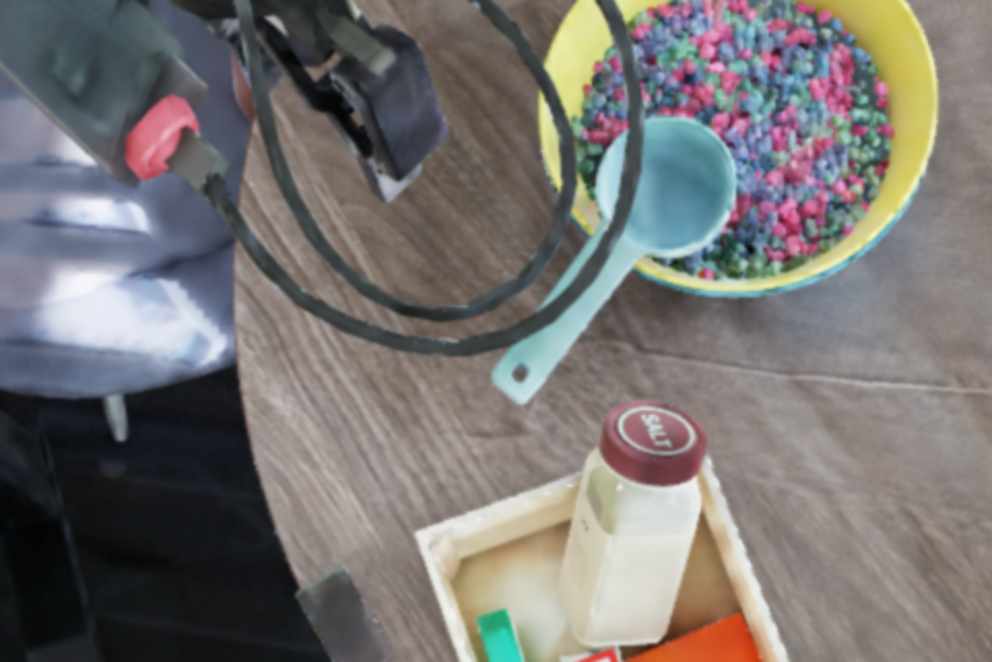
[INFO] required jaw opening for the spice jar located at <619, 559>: 54 millimetres
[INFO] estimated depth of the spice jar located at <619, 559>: 727 millimetres
